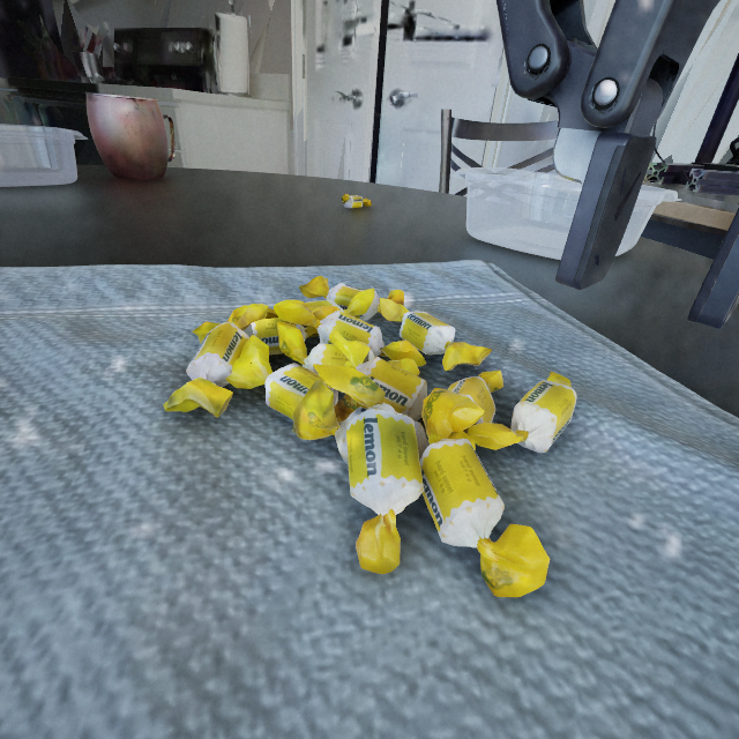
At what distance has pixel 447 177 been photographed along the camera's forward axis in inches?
48.74

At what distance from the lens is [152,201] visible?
455mm

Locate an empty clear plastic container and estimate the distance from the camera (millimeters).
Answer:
[20,161], 461 millimeters

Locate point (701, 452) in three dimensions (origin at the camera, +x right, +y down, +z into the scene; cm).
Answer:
(9.8, 2.4, 12.4)

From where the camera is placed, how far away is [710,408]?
0.522 ft

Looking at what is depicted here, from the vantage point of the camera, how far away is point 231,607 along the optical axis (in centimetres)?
8.1

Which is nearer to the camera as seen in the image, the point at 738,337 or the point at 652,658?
the point at 652,658

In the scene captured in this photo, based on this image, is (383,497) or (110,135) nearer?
(383,497)

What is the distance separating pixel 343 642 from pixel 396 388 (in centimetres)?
6.8

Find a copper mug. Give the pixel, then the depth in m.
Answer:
[134, 134], 0.543 m

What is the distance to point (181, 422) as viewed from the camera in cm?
12.5

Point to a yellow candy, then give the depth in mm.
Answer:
[553, 395], 125 mm

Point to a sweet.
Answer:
[390,450]

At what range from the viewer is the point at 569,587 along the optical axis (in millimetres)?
91

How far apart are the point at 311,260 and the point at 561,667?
0.896 ft

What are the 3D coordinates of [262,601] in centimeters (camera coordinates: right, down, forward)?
(-2.1, 4.6, 8.3)

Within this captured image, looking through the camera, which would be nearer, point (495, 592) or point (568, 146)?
point (495, 592)

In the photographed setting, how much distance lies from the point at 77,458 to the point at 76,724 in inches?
2.55

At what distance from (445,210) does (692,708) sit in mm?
515

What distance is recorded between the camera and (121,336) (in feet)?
0.559

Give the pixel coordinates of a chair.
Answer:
(542, 128)

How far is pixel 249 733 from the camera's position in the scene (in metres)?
0.066
